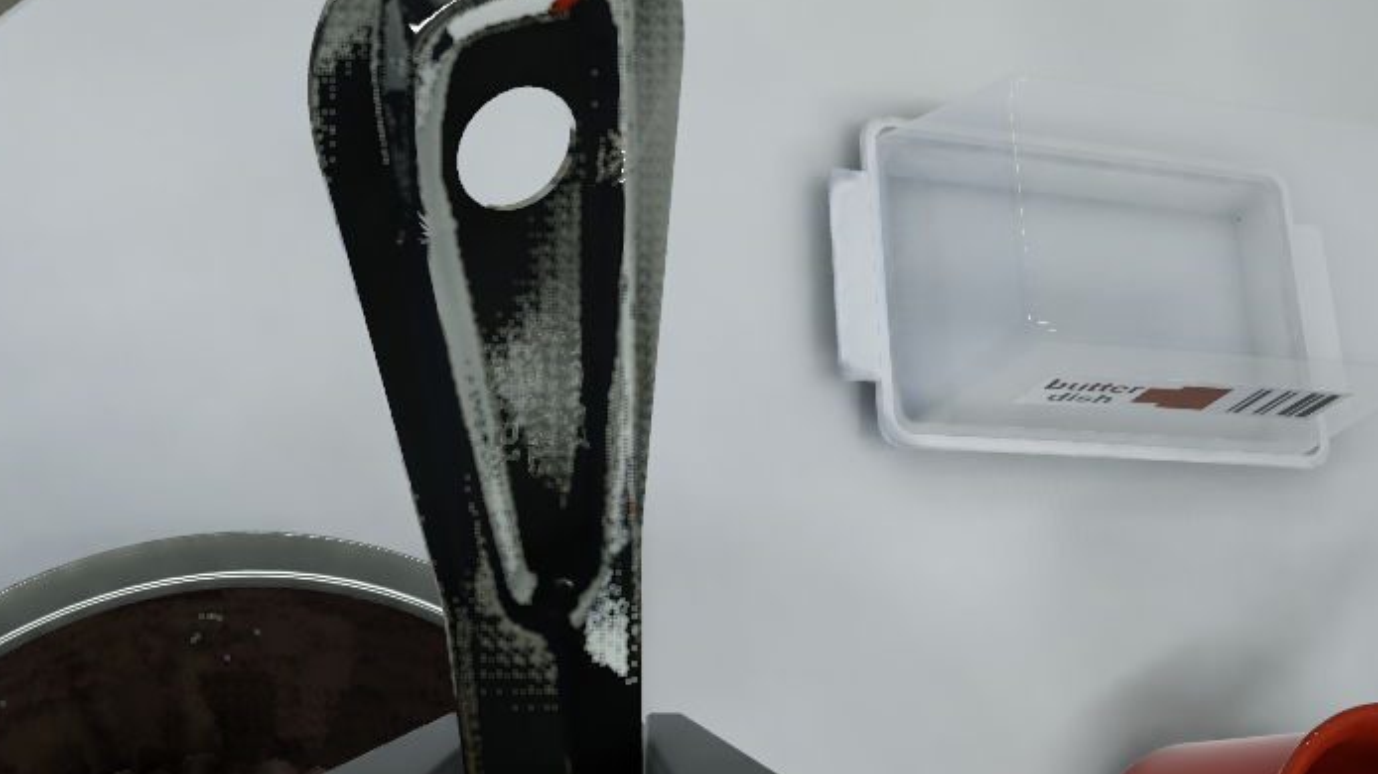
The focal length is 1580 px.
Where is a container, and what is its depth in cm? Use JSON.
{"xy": [1263, 326], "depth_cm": 41.5}
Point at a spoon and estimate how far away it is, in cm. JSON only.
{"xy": [554, 320], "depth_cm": 12.4}
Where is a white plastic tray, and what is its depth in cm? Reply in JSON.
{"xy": [864, 358], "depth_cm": 44.1}
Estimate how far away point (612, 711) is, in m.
0.15
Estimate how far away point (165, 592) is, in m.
0.30
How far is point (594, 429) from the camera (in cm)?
13.1
